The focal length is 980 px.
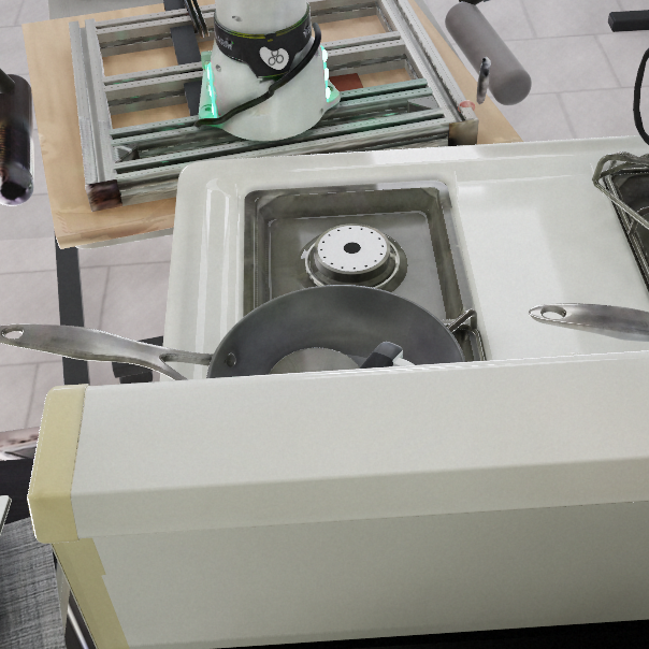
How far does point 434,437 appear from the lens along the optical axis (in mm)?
485

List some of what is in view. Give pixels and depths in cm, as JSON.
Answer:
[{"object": "grate", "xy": [629, 162], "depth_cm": 101.7}, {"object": "pan", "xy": [618, 319], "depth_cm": 71.8}]

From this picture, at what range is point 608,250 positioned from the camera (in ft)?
3.23

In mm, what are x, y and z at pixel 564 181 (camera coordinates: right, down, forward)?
(261, -156, 1066)

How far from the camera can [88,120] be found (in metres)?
1.30

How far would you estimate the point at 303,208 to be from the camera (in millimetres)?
1071

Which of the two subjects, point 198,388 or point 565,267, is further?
point 565,267

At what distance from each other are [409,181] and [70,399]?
642 millimetres

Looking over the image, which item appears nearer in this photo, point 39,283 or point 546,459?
point 546,459

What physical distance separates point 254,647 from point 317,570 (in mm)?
95

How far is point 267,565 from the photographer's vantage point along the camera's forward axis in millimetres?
537

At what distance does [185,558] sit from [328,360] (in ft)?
1.07

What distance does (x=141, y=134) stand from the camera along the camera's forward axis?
1.29 metres

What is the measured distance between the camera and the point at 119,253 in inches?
94.00

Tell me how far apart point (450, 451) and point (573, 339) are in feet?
1.50

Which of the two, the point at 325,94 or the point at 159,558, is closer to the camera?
the point at 159,558

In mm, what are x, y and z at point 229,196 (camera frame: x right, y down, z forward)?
(-104, -140, 1068)

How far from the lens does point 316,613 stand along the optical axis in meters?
0.58
